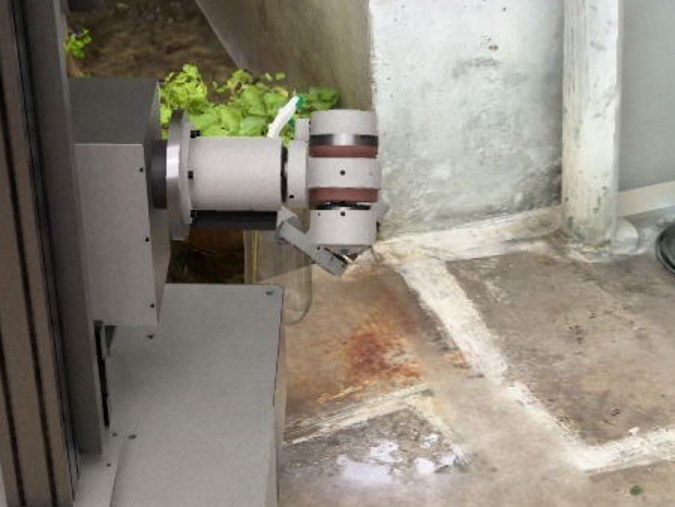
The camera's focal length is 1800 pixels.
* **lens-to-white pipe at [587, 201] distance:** 11 ft
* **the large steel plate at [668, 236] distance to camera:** 11 ft
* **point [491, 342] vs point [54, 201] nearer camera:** Point [54, 201]
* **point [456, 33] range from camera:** 10 ft
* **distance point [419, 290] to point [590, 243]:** 1 ft
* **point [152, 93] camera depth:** 7 ft
